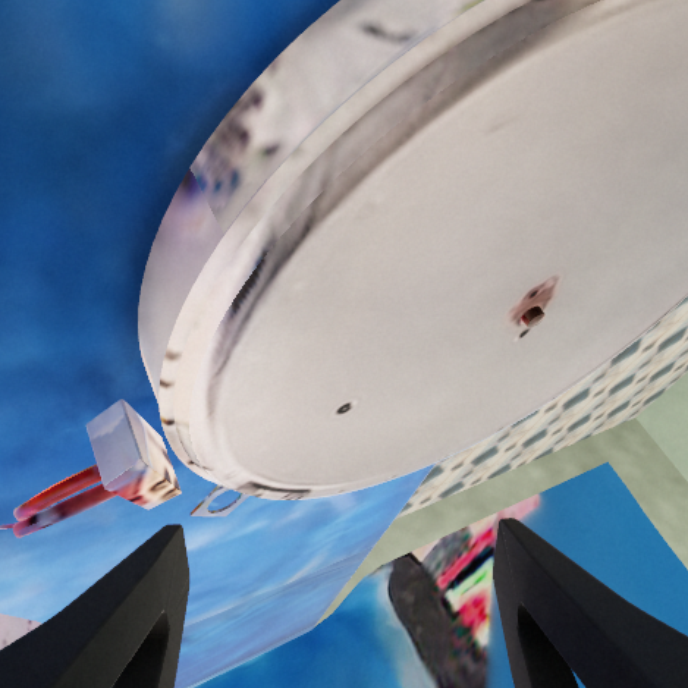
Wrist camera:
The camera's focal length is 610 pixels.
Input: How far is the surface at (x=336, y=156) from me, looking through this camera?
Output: 95 mm.
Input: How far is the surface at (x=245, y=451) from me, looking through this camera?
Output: 154 mm.
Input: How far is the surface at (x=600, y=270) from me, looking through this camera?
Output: 166 mm.
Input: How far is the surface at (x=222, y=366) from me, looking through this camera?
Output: 119 mm.
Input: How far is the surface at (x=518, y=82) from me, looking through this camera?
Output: 94 mm.
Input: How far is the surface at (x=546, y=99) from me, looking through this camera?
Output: 100 mm.
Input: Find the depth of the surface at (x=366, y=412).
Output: 169 mm.
